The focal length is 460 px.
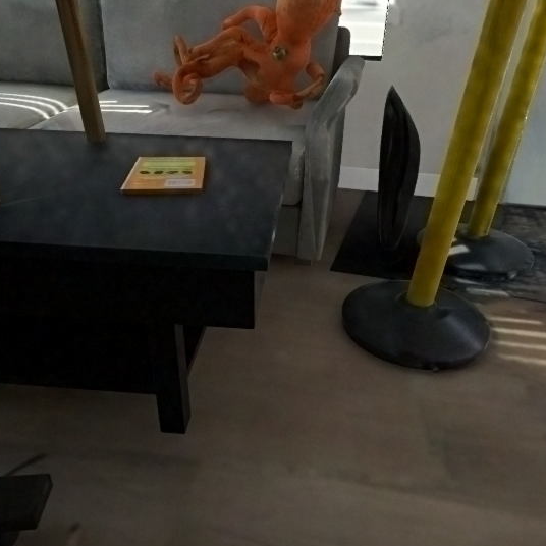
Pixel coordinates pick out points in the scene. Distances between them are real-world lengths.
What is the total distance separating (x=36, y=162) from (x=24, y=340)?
1.136ft

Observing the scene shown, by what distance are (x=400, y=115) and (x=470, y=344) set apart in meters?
0.627

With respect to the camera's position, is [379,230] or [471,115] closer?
[471,115]

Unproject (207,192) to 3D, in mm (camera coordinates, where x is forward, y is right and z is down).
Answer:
(783, -111, -137)

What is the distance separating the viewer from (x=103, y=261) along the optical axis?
0.607 m

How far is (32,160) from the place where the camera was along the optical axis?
3.028 feet

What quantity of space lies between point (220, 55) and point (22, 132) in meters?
0.590

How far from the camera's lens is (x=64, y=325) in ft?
3.073

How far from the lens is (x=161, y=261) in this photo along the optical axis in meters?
0.600

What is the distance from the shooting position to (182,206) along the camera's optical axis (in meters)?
0.725

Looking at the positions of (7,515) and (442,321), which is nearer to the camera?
(7,515)

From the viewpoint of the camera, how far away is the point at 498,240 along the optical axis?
144.2 cm

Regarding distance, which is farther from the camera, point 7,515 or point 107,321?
point 107,321

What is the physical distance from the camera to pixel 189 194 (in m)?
0.773

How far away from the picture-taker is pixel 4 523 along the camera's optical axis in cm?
59.8

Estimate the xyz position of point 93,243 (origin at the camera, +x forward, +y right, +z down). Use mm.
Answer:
(605, -233, -38)

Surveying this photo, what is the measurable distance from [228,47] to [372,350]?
0.949 meters
